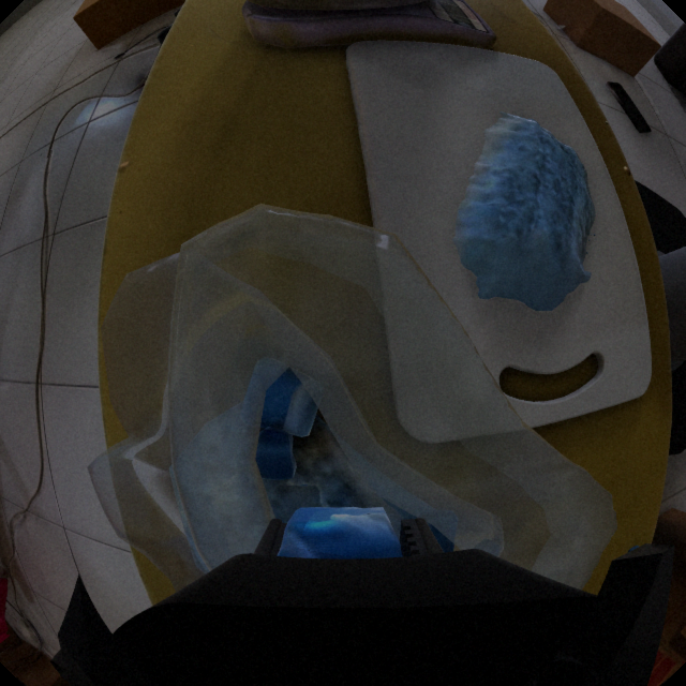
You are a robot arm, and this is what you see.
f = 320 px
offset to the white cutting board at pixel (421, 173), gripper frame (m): 0.046 to the right; 0.165 up; 0.087 forward
